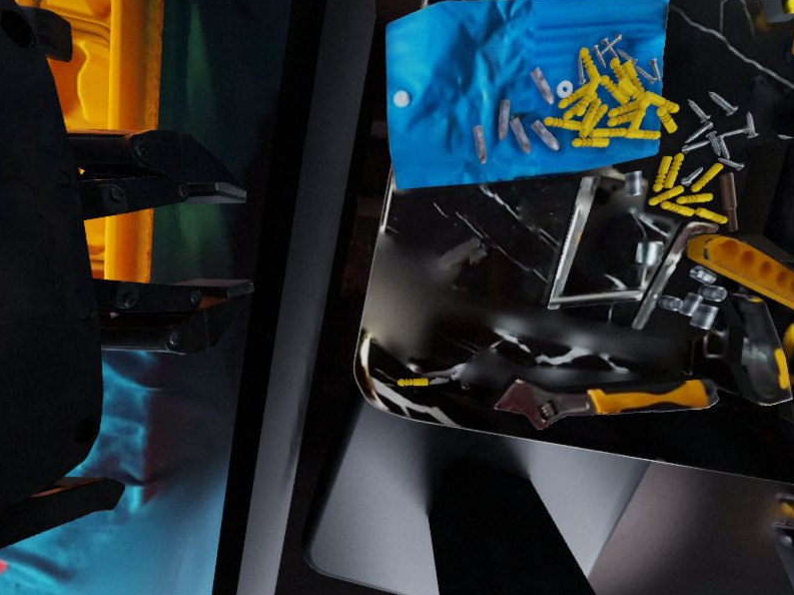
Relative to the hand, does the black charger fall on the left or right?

right

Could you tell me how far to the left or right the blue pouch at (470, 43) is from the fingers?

Looks like 117 millimetres to the right.

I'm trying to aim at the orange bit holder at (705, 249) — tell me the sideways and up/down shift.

Jog 284 millimetres to the right and 7 millimetres down.

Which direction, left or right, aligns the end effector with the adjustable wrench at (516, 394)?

From what I can see, right.

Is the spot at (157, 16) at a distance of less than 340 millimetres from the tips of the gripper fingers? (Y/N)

Y

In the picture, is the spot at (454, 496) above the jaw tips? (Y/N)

N.

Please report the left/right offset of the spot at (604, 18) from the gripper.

I'd say 200 millimetres to the right.

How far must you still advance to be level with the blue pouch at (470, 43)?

Looks like 95 millimetres.

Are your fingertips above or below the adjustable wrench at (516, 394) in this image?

In the image, the fingertips are above the adjustable wrench at (516, 394).

